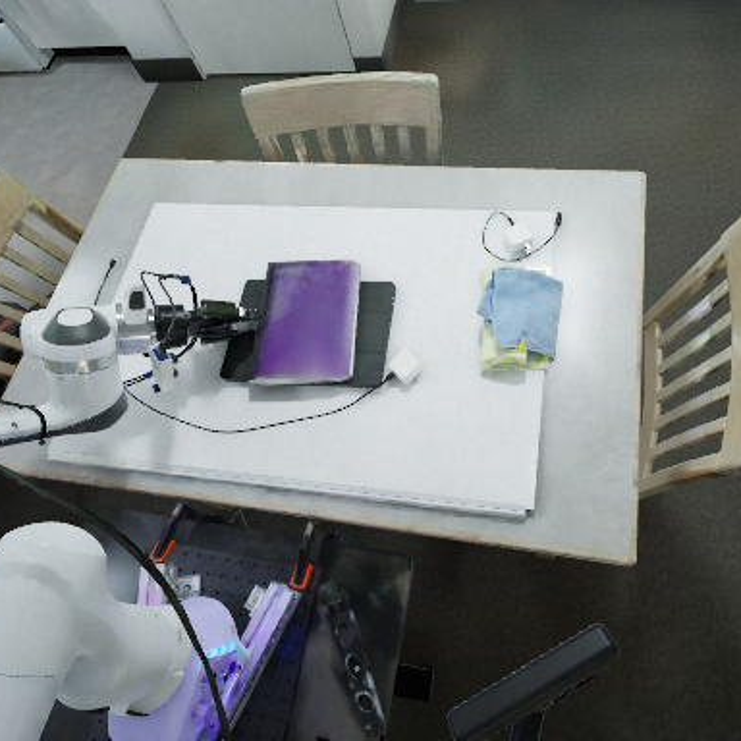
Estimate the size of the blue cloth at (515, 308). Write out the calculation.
True span ≈ 14.9 cm
Edge pixels: (478, 301), (559, 318)
Span in the image = √((559 − 478)² + (318 − 301)²) = 83 px
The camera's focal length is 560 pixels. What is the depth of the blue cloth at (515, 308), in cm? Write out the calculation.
Depth = focal length × true span ÷ span in the image = 560 × 14.9 ÷ 83 = 100.5 cm
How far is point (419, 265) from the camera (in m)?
1.105
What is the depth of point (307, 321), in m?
1.046
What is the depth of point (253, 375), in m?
1.006
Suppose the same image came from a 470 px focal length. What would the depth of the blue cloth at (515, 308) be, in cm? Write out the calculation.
Depth = focal length × true span ÷ span in the image = 470 × 14.9 ÷ 83 = 84.4 cm
